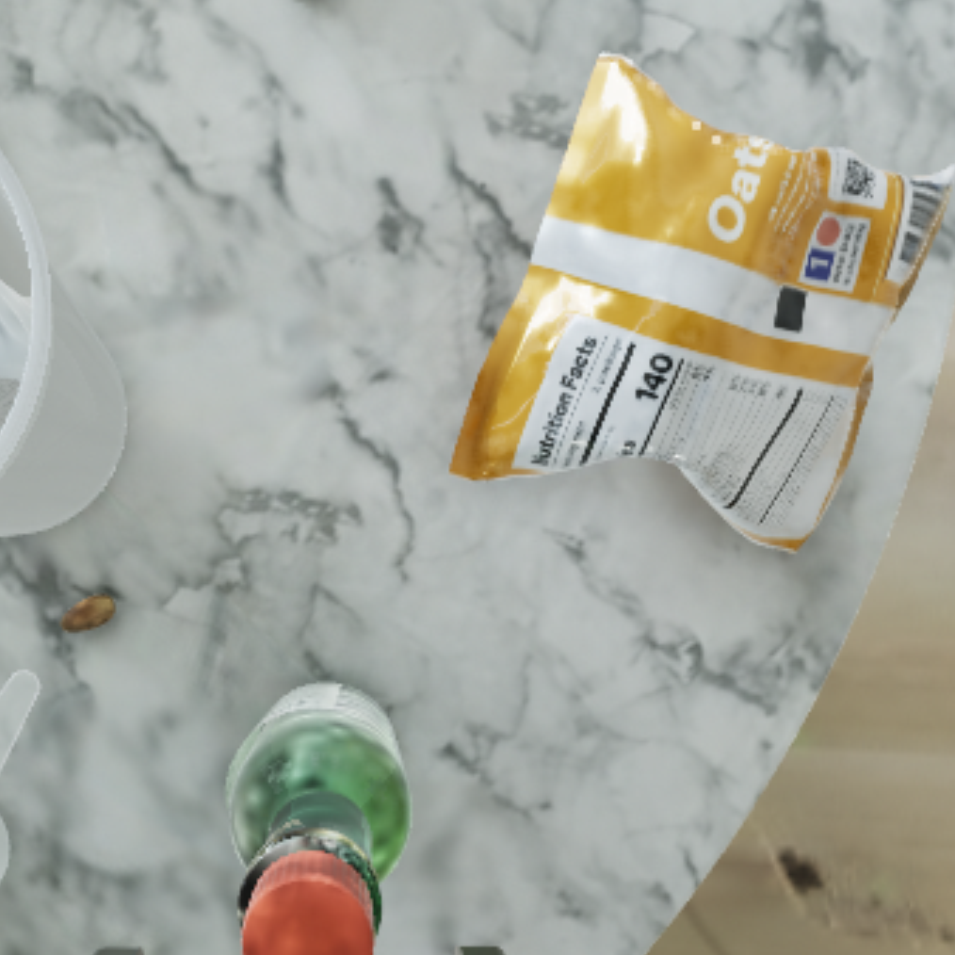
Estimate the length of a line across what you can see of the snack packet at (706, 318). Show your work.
Physical size: about 11.5 cm
Opposite edges: (531, 257), (872, 376)
Size in the image = sqrt((872 - 531)^2 + (376 - 257)^2) = 361 px
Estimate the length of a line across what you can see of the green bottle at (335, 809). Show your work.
Physical size: about 4.7 cm
Opposite edges: (228, 809), (412, 809)
Size in the image = 412 - 228 = 184 px
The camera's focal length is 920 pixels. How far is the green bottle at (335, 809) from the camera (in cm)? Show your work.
Depth = focal length * physical size / size in the image = 920 * 4.7 / 184 = 23.5 cm
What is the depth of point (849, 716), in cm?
108.5
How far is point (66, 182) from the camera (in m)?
0.332
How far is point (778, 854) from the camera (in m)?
1.090
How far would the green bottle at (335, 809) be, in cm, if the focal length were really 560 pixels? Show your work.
Depth = focal length * physical size / size in the image = 560 * 4.7 / 184 = 14.3 cm
